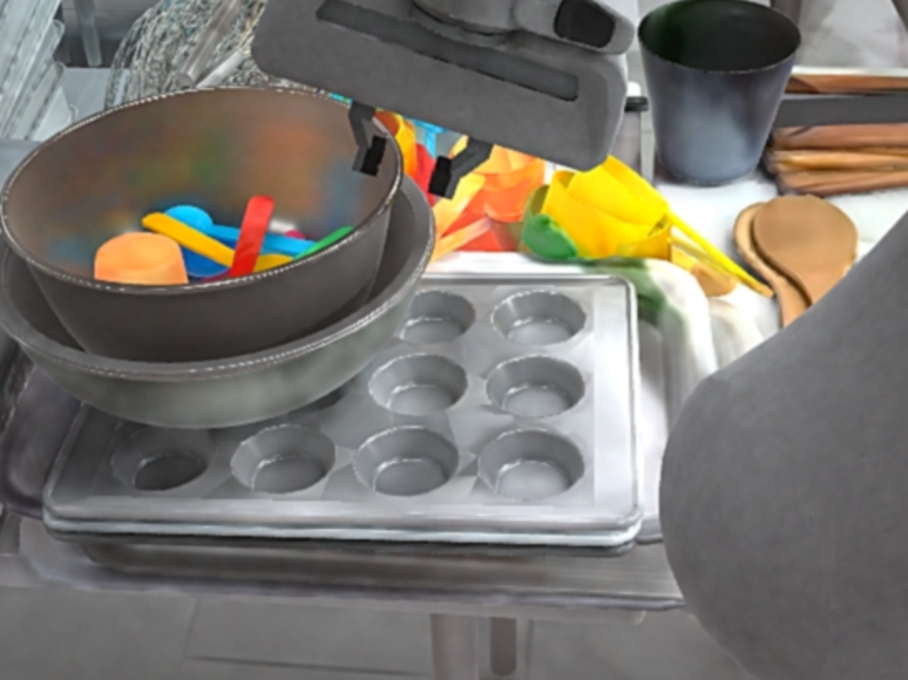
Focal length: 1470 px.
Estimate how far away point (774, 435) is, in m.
0.394
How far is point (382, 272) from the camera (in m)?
0.906
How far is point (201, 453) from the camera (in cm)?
85.7
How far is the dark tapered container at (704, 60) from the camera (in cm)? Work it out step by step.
Actual size ≈ 10.6 cm
Opposite edges: (645, 89), (784, 89)
Size in pixels = 784 - 645 = 139 px
Distance = focal length * actual size / size in pixels = 1470 * 10.6 / 139 = 112.1 cm
